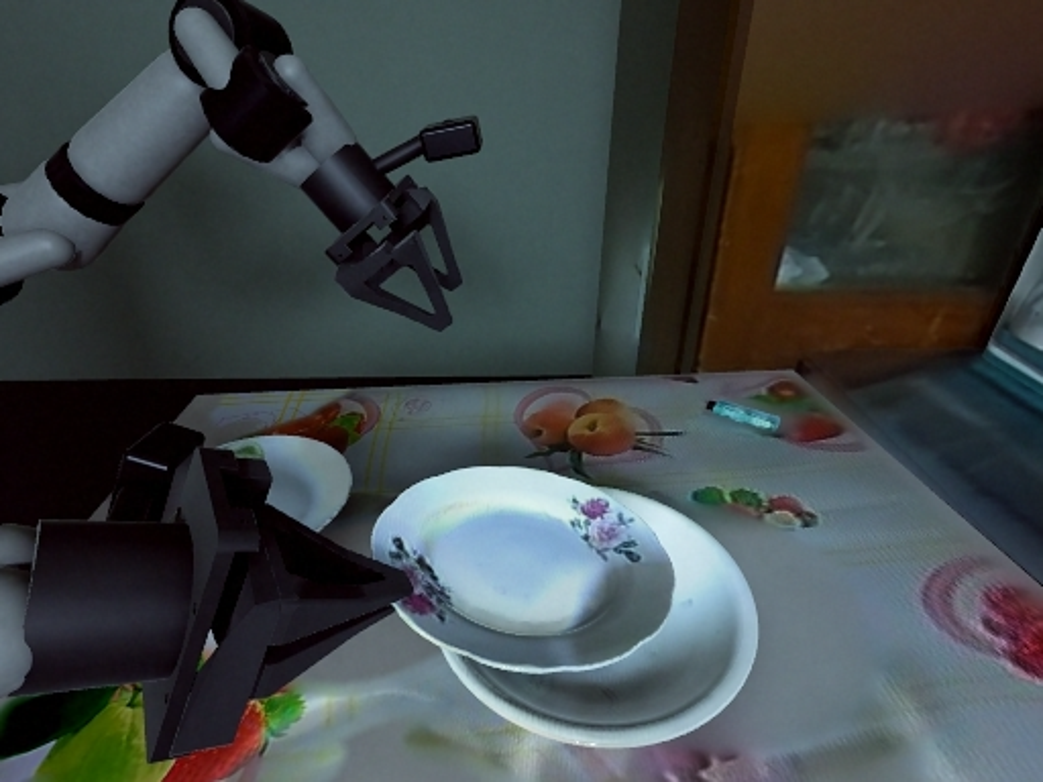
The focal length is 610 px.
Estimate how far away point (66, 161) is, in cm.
45.1
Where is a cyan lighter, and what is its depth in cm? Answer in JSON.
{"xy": [764, 418], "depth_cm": 62.8}
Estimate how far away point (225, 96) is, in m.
0.39
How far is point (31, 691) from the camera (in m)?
0.19
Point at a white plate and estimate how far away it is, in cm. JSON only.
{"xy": [524, 571], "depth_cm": 33.4}
